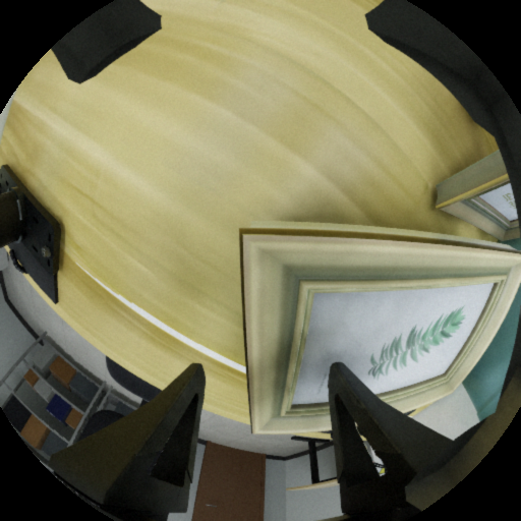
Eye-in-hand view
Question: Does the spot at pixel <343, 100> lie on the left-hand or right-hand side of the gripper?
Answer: Right!

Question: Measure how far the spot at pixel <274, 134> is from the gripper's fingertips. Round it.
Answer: Estimated at 0.14 m.

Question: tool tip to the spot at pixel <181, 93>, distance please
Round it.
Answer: Distance is 0.18 m.

